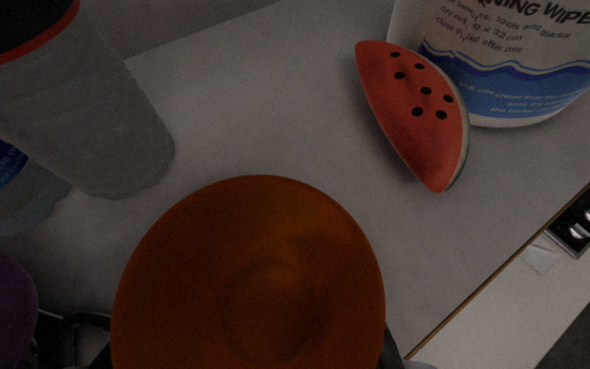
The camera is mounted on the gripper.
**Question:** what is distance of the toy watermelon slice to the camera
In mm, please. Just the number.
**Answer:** 149

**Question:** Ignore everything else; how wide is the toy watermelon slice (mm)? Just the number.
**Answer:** 52

